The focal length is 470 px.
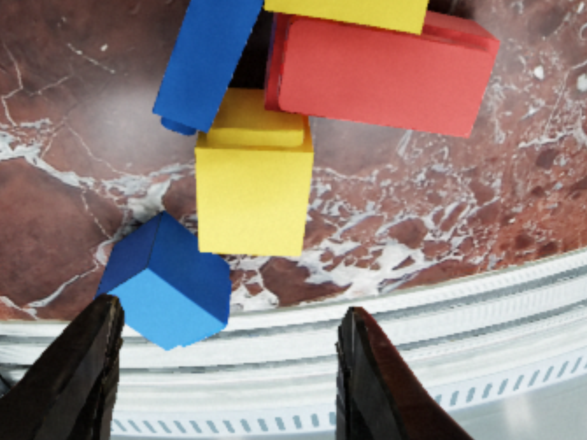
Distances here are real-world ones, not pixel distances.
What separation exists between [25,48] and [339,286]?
0.16 metres

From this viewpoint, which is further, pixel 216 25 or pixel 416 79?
pixel 416 79

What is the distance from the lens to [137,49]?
0.13 m

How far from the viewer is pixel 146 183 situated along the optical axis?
0.17 meters

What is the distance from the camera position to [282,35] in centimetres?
11.6

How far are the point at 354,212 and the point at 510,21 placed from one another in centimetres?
8.9

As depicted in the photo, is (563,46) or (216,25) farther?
(563,46)

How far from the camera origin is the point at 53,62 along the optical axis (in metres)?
0.13

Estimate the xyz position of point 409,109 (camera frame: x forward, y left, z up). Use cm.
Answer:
(12.7, -3.3, 3.0)

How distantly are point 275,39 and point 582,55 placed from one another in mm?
113

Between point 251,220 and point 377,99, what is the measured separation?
5.0 centimetres

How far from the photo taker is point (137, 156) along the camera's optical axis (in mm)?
159

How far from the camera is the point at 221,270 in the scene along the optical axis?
187 millimetres

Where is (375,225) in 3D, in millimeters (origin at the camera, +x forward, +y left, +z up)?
(184, -32, -2)

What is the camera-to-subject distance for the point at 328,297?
8.26 inches

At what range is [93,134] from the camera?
15.2cm
